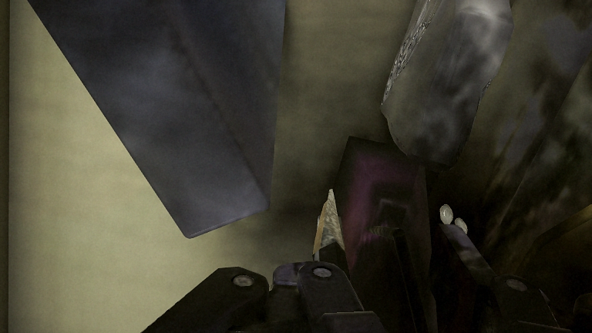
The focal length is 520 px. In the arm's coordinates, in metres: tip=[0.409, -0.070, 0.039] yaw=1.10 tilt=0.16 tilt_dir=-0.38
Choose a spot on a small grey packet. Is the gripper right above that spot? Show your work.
Small grey packet: at (443, 70)
Going straight down, the gripper lands at: (355, 138)
Error right in the image: about 0.017 m
Error up in the image: about 0.051 m
Image right, in the arm's axes = (cos(yaw), sin(yaw)) = (cos(1.10), sin(1.10)) = (0.454, 0.891)
Image up, in the arm's axes = (-sin(yaw), cos(yaw)) = (-0.891, 0.454)
Move = error right * image right + error up * image up = 0.017 * (0.454, 0.891) + 0.051 * (-0.891, 0.454) = (-0.038, 0.038) m
Goal = tip + move = (0.409, -0.070) + (-0.038, 0.038) = (0.371, -0.032) m
Distance to move = sqrt((-0.038)^2 + 0.038^2) = 0.054 m
Lined up (within 0.02 m)? 0.054 >= 0.02, so no
